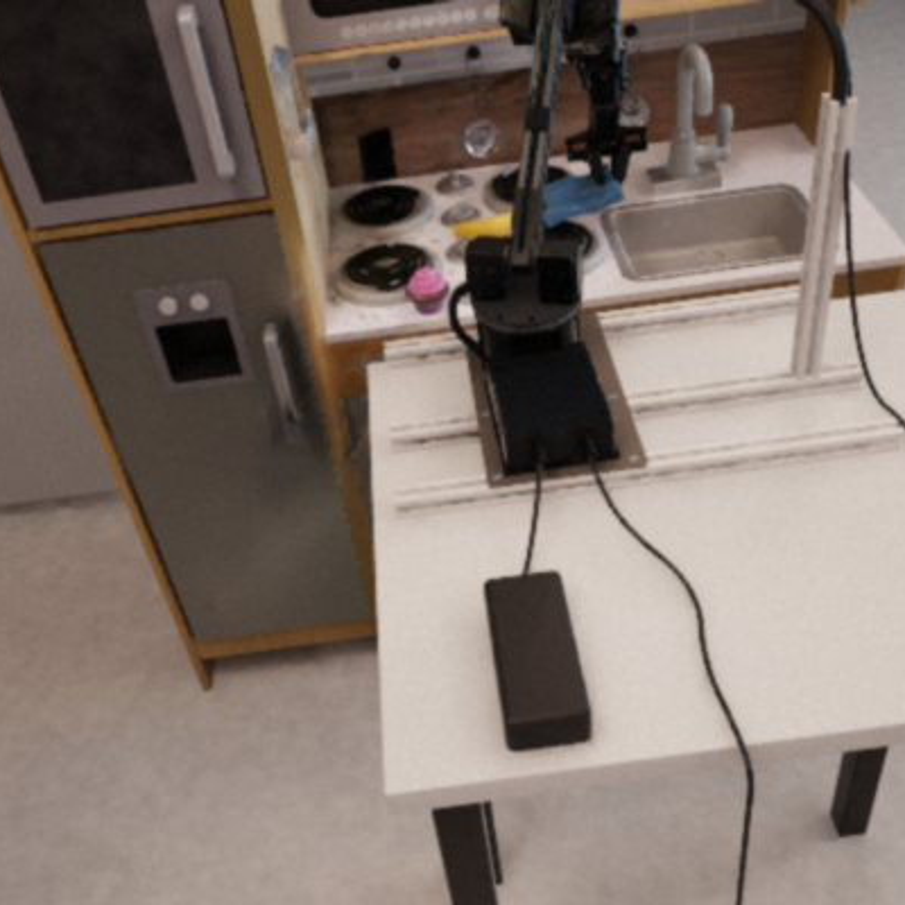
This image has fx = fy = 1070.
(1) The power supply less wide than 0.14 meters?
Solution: Yes
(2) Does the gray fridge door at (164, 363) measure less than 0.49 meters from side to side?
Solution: Yes
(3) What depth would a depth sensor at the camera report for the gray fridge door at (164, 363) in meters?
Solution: 1.2 meters
